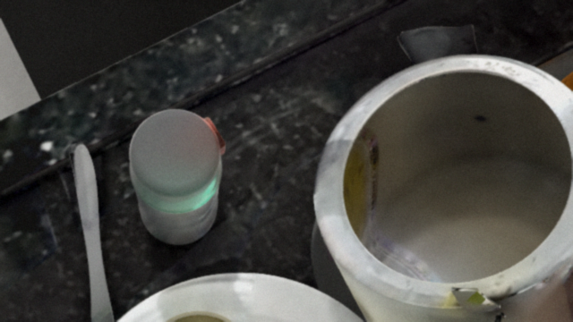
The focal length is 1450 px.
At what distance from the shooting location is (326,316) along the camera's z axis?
3.424ft

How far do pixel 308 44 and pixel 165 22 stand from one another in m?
0.633

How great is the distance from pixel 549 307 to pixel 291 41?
0.933 feet

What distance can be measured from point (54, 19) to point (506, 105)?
0.783 metres

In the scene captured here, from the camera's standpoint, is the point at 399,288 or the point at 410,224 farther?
the point at 410,224

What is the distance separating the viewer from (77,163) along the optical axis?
105.4 centimetres

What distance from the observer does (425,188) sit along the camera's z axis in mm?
1149

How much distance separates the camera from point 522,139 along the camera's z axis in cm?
110.5

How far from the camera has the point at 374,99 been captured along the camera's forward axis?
1025 millimetres

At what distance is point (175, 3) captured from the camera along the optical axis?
172.1 centimetres

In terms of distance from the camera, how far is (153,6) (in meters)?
1.719

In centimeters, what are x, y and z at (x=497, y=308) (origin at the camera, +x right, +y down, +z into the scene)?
(13.4, 9.4, 92.0)

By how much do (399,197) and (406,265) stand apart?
5.7 centimetres

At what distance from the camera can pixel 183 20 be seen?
1.717m

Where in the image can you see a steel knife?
(98,303)

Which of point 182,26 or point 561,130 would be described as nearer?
point 561,130

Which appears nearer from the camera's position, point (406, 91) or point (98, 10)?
point (406, 91)

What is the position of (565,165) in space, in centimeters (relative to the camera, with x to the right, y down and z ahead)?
(21.2, 0.4, 109.9)
